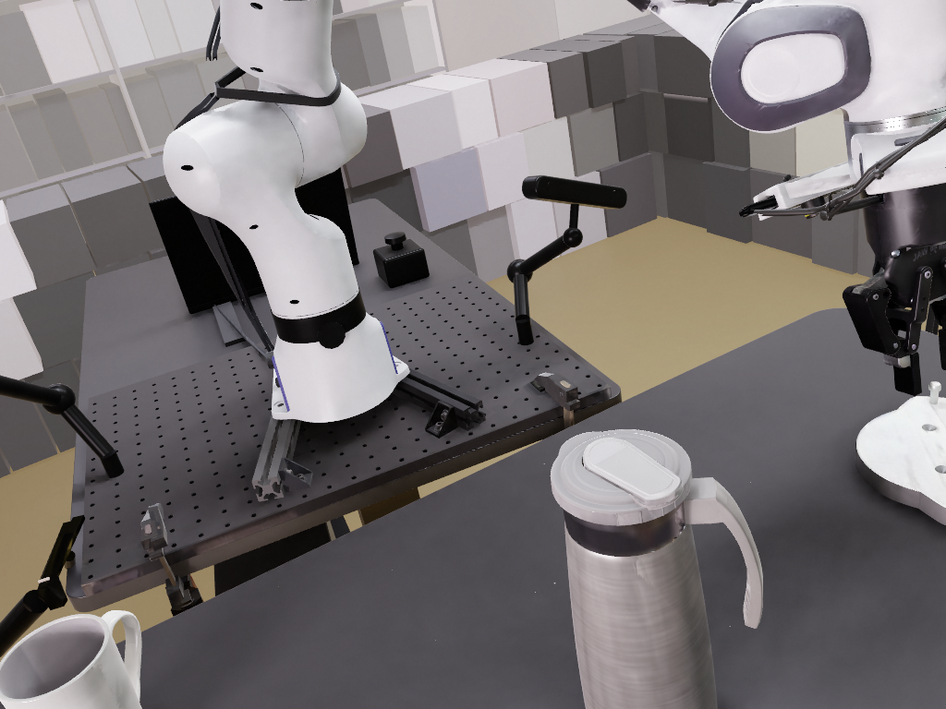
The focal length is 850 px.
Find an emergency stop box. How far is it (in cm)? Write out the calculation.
Position in the image: (393, 271)
Opposite edges: (392, 232), (407, 283)
Span in pixels = √((407 - 392)² + (283 - 232)²) = 53 px
Real span ≈ 9.6 cm
Depth = focal length · real span / span in pixels = 850 · 9.6 / 53 = 154.0 cm
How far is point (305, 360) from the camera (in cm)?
104.0
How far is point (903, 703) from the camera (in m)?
0.613
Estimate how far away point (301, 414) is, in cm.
107.3
